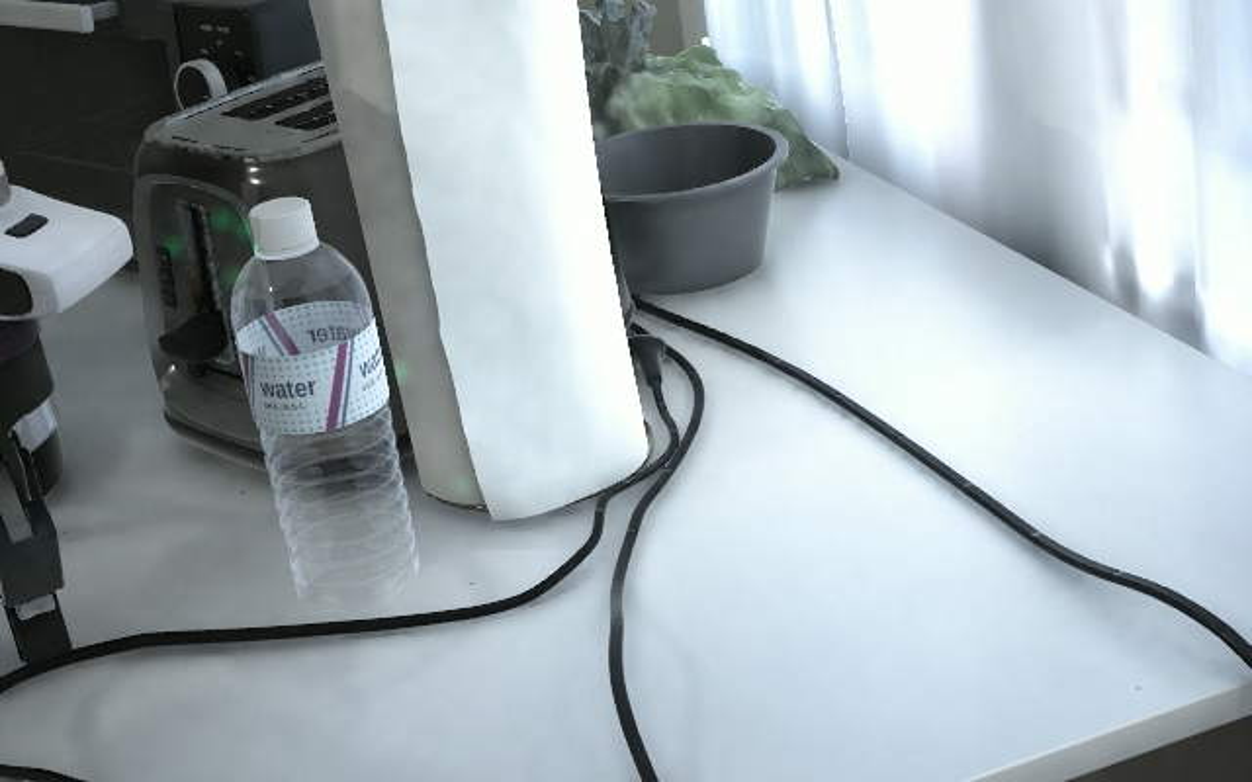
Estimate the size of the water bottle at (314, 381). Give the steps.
True span ≈ 17.3 cm
Endpoints: (289, 254), (360, 611)
Apparent span = √((360 - 289)² + (611 - 254)²) = 364 px
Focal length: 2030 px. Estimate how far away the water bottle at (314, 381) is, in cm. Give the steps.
Depth = focal length · true span / apparent span = 2030 · 17.3 / 364 = 96.5 cm
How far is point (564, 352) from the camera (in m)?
0.988
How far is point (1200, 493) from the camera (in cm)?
95.1
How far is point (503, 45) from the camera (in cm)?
92.0
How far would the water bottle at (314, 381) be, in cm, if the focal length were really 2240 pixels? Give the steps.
Depth = focal length · true span / apparent span = 2240 · 17.3 / 364 = 106.5 cm
